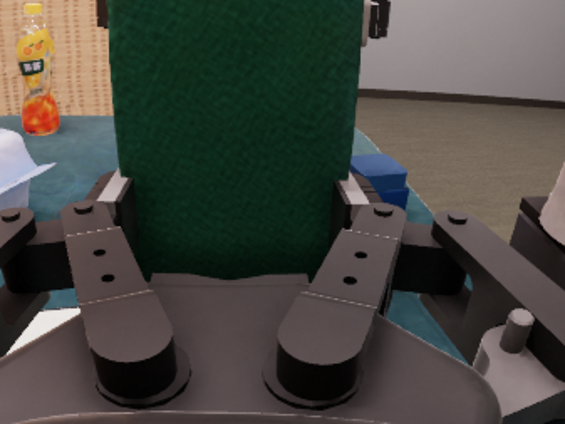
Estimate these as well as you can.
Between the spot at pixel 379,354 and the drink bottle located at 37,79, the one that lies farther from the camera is the drink bottle located at 37,79.
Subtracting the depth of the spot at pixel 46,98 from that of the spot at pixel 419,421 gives -62.3cm.
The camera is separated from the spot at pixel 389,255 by 8.8cm.
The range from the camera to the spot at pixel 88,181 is 57.3cm.
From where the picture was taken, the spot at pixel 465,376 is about 6.7cm away.
